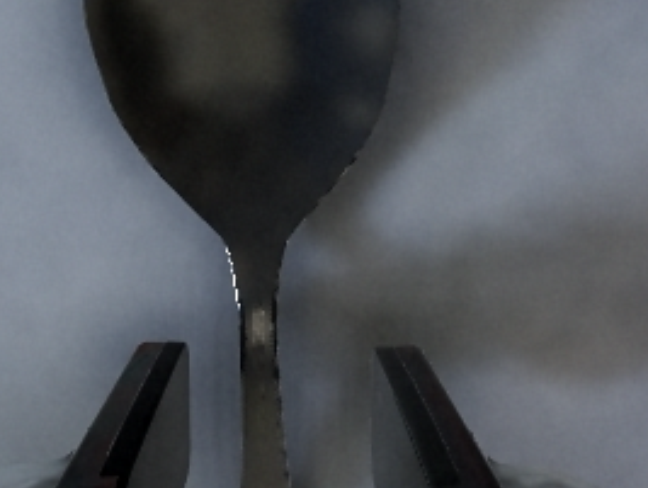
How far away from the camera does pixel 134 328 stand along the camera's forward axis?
0.311ft

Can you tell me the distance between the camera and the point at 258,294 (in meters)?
0.086

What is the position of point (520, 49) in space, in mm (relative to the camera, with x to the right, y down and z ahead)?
(27, -28, 80)

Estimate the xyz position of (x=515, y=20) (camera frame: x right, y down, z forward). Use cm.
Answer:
(2.6, -3.1, 7.8)

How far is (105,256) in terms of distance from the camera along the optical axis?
0.089m

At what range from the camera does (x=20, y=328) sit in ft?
0.306

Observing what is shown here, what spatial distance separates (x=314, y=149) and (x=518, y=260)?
38mm

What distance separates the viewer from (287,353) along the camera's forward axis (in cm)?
9.9

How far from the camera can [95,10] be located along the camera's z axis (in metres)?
0.062

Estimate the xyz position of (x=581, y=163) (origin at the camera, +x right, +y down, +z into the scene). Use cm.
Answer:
(3.8, -1.3, 8.8)

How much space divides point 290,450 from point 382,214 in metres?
0.048

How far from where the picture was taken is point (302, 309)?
0.095 metres

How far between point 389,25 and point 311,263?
4.0cm

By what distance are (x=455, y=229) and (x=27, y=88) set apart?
0.219 feet

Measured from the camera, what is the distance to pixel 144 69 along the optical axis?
71 mm

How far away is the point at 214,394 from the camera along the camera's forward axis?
0.332ft
